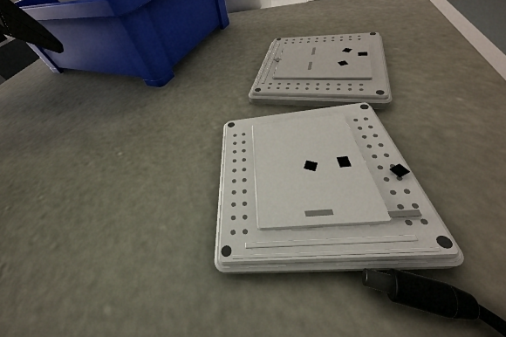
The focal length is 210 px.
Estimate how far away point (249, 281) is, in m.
0.079
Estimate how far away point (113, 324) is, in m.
0.079
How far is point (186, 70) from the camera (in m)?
0.195
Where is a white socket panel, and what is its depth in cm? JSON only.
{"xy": [358, 186], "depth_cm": 8.5}
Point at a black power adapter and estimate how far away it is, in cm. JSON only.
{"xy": [435, 298], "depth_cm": 5.9}
